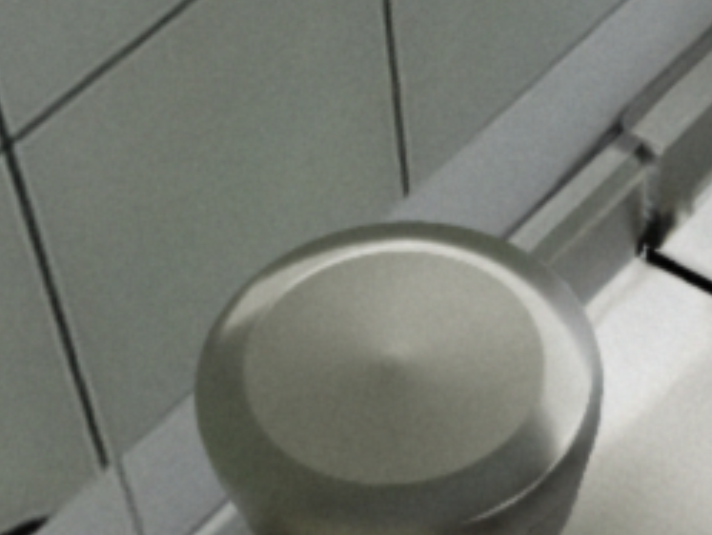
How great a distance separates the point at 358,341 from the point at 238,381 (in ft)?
0.066

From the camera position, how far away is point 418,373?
311 millimetres

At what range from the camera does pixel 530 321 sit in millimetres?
316

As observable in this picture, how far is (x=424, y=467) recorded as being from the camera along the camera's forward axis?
0.300 meters

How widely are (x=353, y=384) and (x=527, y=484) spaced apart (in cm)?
3.2

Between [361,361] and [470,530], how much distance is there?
0.034m

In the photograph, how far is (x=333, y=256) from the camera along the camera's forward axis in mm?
329

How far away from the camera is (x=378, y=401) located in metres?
0.308

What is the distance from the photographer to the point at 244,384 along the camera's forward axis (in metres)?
0.313

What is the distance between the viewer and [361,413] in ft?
1.008

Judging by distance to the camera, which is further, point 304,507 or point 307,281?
point 307,281

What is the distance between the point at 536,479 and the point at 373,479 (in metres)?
0.024

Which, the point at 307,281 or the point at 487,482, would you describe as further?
the point at 307,281

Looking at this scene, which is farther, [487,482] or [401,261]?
[401,261]

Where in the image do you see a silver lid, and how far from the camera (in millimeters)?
(404, 430), 304 millimeters

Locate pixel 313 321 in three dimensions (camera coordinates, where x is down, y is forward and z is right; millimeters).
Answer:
(9, 320, -7)

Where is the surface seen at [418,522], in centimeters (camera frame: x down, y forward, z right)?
(3.7, 29.4, 0.9)

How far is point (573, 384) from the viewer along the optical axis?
308 millimetres
